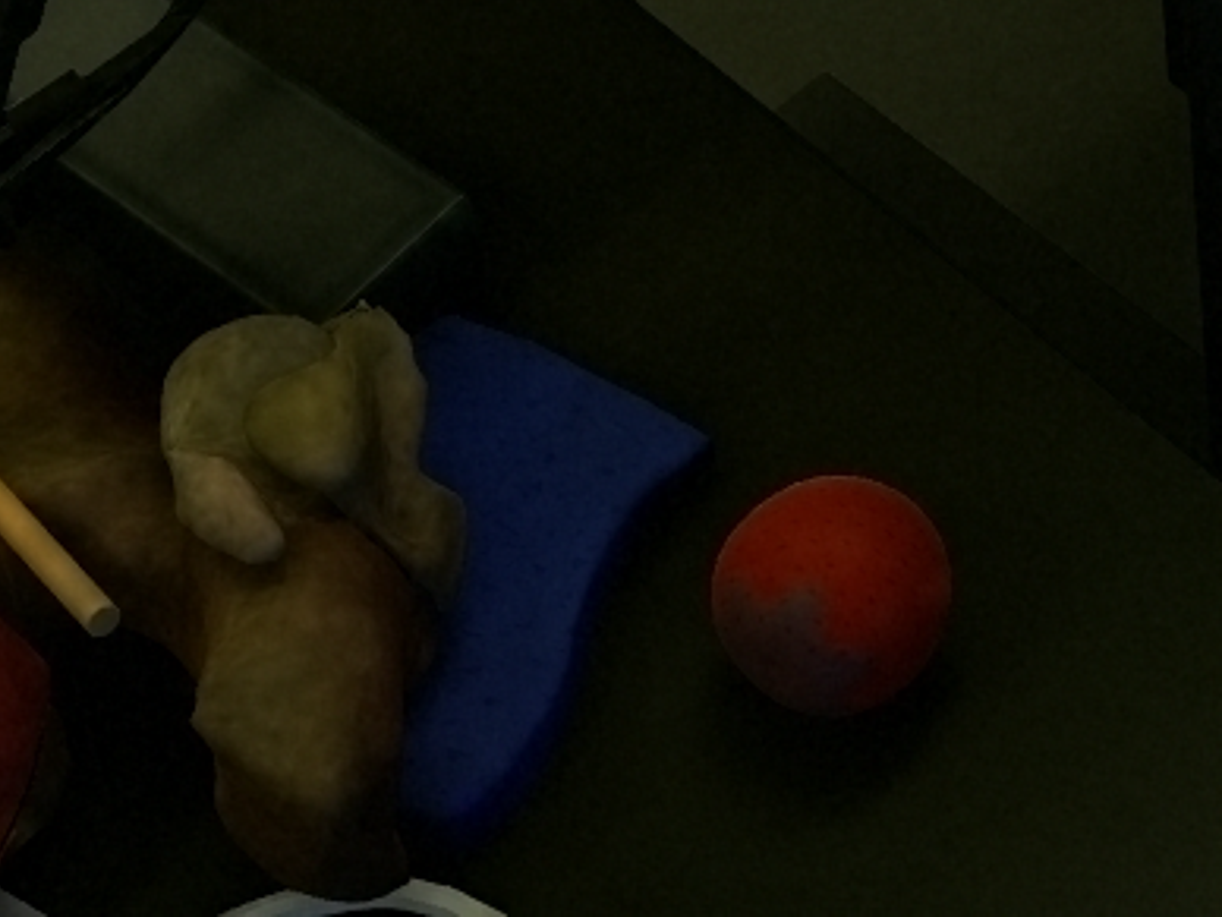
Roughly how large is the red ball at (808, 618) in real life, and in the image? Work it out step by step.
Actual size ≈ 4.9 cm
Edge pixels: (749, 678), (919, 508)
Size in pixels = √((919 − 749)² + (678 − 508)²) = 240 px
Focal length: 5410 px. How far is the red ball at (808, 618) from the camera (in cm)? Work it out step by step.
Distance from the camera = focal length × actual size ÷ size in pixels = 5410 × 4.9 ÷ 240 = 110.5 cm
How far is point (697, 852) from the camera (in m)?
1.101
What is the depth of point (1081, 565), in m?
1.127
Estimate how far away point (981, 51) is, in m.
2.147
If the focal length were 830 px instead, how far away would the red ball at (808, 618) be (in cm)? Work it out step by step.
Distance from the camera = focal length × actual size ÷ size in pixels = 830 × 4.9 ÷ 240 = 16.9 cm
